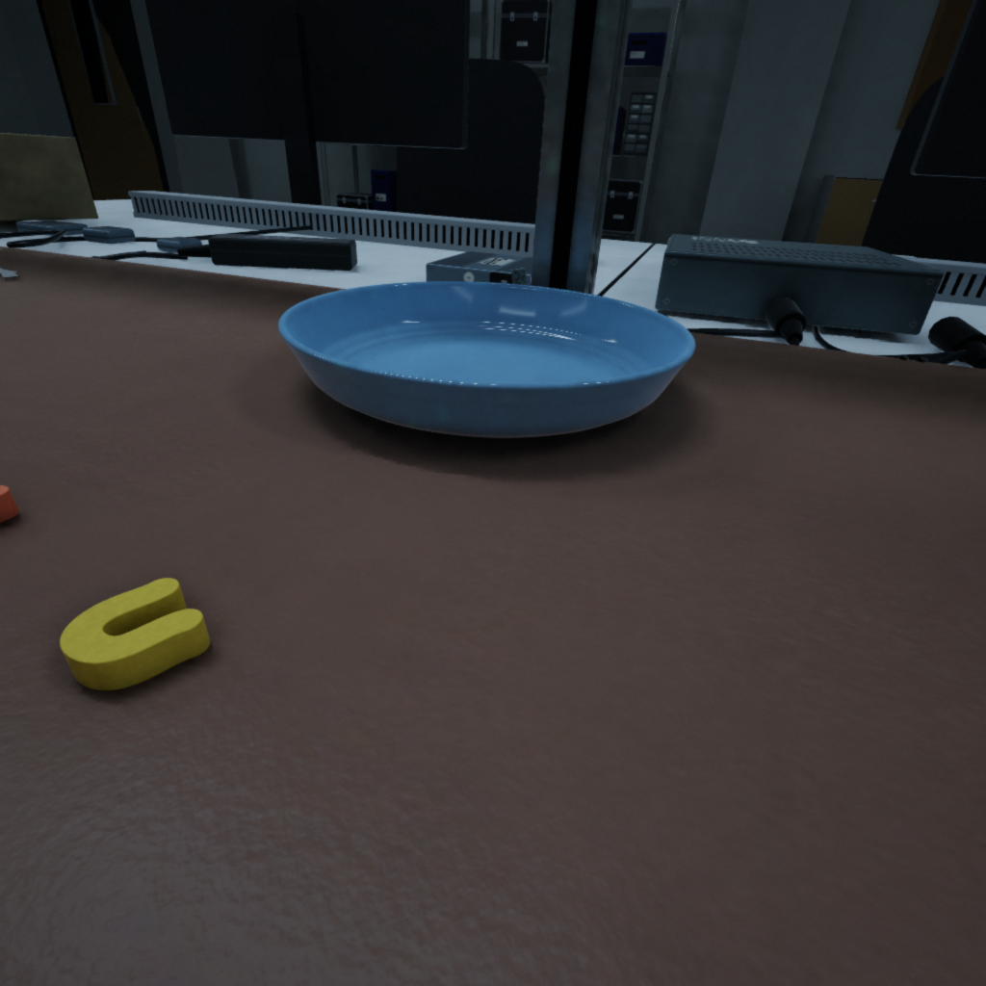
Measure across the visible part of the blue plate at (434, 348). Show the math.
True span ≈ 15.3 cm
Opposite edges: (291, 350), (680, 369)
Span in the image = √((680 − 291)² + (369 − 350)²) = 389 px
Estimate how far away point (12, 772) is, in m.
0.100
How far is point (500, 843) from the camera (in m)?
0.093
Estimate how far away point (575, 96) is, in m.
0.333
